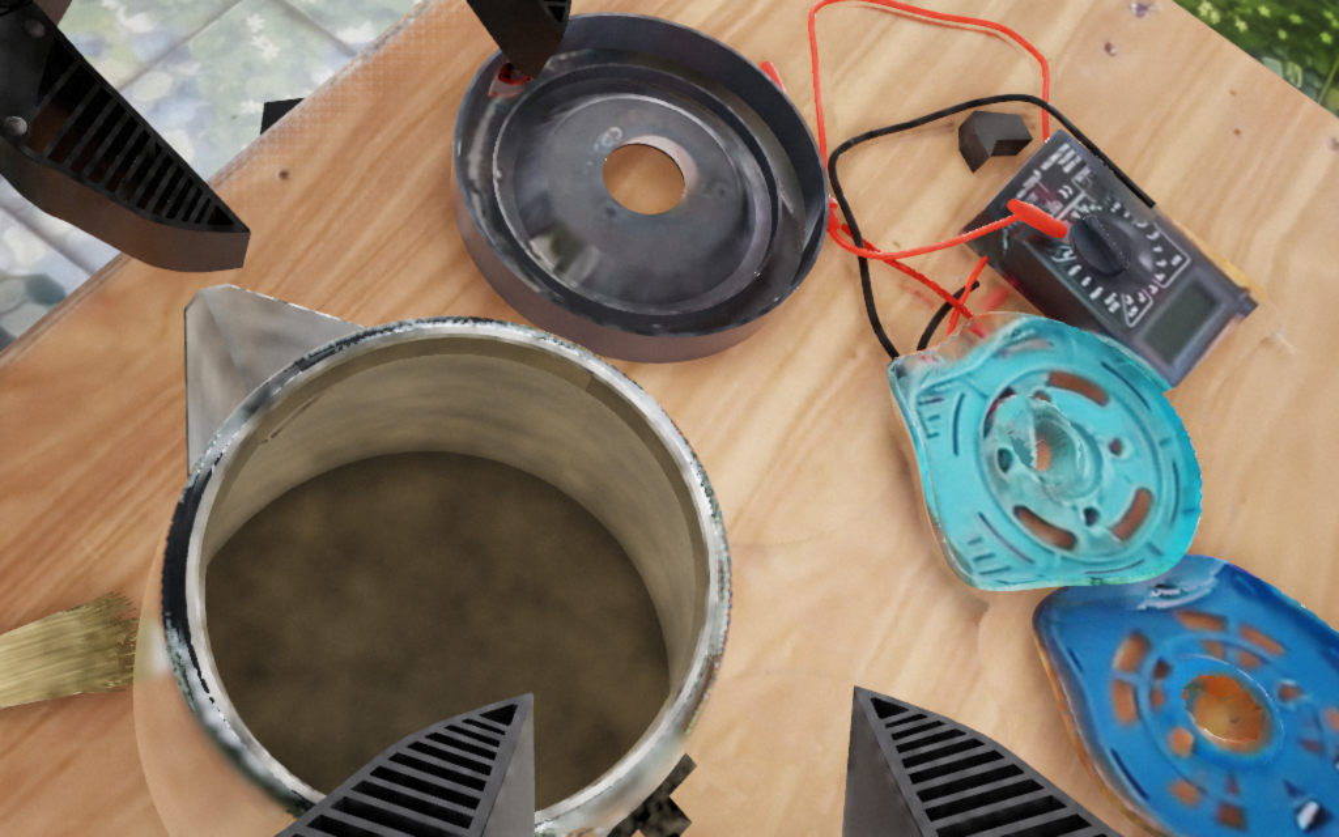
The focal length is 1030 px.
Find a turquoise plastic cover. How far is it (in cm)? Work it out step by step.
Location: (1075, 501)
Endpoints: (1007, 311), (1091, 584)
Size in the image = √((1091 - 1007)² + (584 - 311)²) = 286 px
Physical size ≈ 11.7 cm
Distance = focal length × physical size / size in the image = 1030 × 11.7 / 286 = 42.1 cm
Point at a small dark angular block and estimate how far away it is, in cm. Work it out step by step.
Location: (1002, 132)
Endpoints: (958, 148), (1023, 120)
Size in the image = √((1023 - 958)² + (148 - 120)²) = 71 px
Physical size ≈ 3.4 cm
Distance = focal length × physical size / size in the image = 1030 × 3.4 / 71 = 49.3 cm
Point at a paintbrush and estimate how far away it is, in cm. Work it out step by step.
Location: (83, 659)
Endpoints: (62, 612), (74, 694)
Size in the image = √((74 - 62)² + (694 - 612)²) = 83 px
Physical size ≈ 2.5 cm
Distance = focal length × physical size / size in the image = 1030 × 2.5 / 83 = 31.0 cm
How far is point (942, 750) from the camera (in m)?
0.12
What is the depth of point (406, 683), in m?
0.32
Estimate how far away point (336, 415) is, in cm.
28.1
